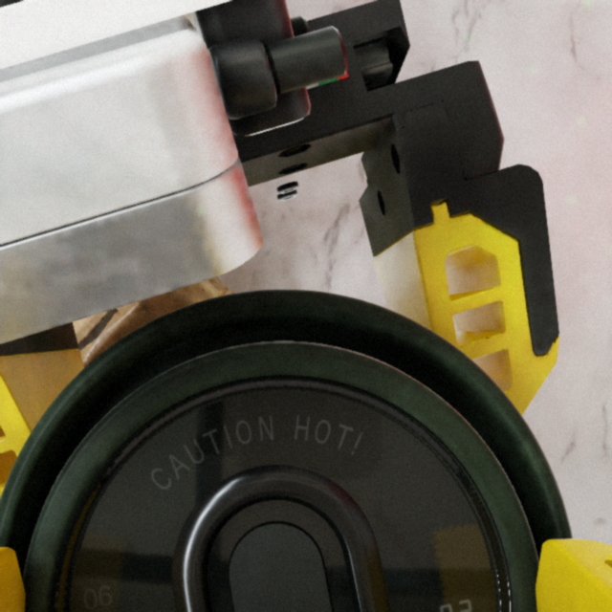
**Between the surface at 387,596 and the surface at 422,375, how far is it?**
3.7cm.

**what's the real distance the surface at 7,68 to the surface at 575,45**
23.3cm.

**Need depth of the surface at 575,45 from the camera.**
25.4cm.

